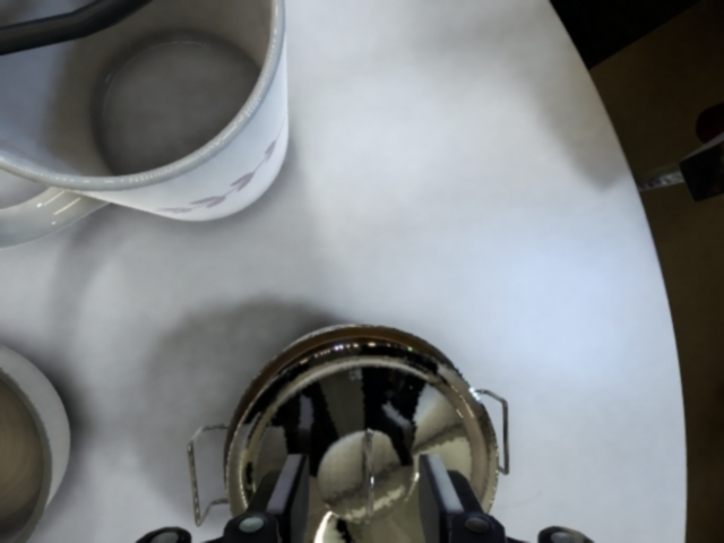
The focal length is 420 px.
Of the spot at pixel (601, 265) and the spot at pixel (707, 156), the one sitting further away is the spot at pixel (601, 265).
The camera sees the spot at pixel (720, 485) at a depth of 1138 millimetres.
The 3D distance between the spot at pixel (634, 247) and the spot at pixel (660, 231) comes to 1045 millimetres.
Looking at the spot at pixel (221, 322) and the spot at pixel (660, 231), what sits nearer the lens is the spot at pixel (221, 322).
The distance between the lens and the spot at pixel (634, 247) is 223 millimetres.
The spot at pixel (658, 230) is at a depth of 1066 millimetres.
